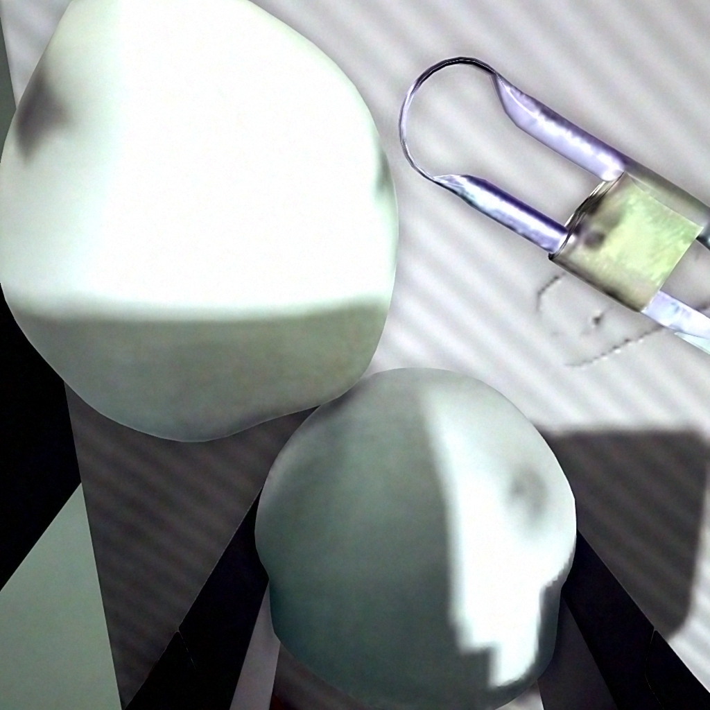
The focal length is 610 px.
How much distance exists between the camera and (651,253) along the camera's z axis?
115mm

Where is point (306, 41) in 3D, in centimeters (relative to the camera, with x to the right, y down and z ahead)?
(-0.7, -4.2, 8.1)

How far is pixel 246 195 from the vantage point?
0.251 feet

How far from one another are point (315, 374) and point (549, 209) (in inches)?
2.37

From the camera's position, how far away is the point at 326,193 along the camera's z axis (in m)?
0.080

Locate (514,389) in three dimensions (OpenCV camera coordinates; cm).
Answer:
(3.4, 0.7, 13.2)

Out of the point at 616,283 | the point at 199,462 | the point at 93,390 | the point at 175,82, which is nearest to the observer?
the point at 175,82

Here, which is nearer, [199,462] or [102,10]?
[102,10]

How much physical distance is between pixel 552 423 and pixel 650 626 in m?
0.053

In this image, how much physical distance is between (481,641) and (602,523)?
0.070 m

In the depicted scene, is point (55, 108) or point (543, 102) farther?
point (543, 102)

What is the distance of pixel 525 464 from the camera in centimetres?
9.0

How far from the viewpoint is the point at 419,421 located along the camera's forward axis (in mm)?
88

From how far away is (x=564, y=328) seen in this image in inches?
4.99

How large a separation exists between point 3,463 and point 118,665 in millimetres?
300

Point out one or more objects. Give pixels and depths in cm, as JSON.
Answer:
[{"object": "white cotton ball", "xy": [448, 613], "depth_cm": 8.5}, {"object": "metal thread snips", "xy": [654, 221], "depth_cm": 11.4}]

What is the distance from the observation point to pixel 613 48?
0.355 feet

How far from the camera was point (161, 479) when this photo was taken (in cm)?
13.9
